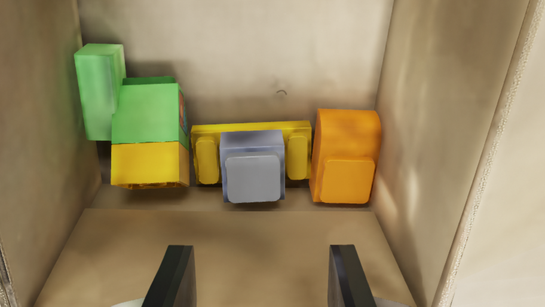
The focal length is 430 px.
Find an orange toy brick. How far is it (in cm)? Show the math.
Position in the image: (340, 147)
Edge pixels: (340, 203), (351, 109)
Span in the image = √((351 − 340)² + (203 − 109)²) = 95 px
True span ≈ 5.1 cm
Distance from the camera = focal length × true span / span in the image = 430 × 5.1 / 95 = 23.1 cm
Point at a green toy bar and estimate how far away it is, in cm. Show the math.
Position in the image: (95, 99)
Edge pixels: (97, 43), (107, 140)
Span in the image = √((107 − 97)² + (140 − 43)²) = 98 px
True span ≈ 4.7 cm
Distance from the camera = focal length × true span / span in the image = 430 × 4.7 / 98 = 20.6 cm
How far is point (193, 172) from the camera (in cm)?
24.9
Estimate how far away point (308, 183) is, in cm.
25.8
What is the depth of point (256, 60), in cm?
22.2
